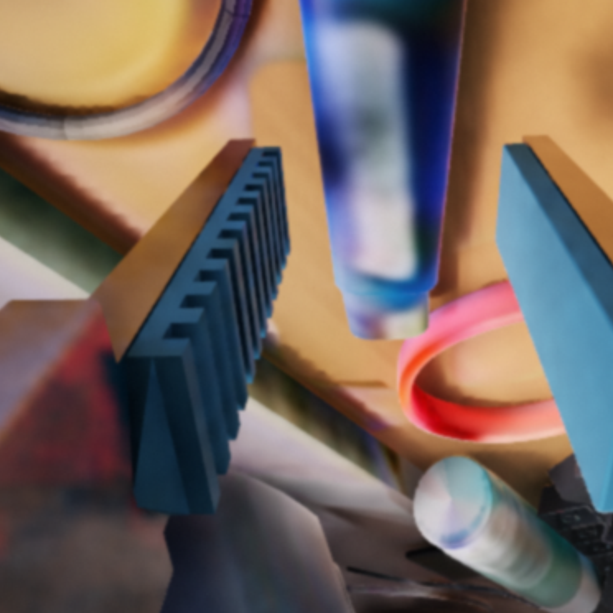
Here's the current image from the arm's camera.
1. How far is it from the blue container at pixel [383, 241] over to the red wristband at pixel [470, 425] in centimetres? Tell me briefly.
Roughly 8.1 centimetres in a straight line.
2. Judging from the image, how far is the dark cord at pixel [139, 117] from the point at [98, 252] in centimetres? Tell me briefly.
Just about 3.6 centimetres.
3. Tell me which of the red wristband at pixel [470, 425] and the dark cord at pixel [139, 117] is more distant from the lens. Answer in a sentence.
The red wristband is farther.
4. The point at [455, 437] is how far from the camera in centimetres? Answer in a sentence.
I'd estimate 15.9 centimetres.
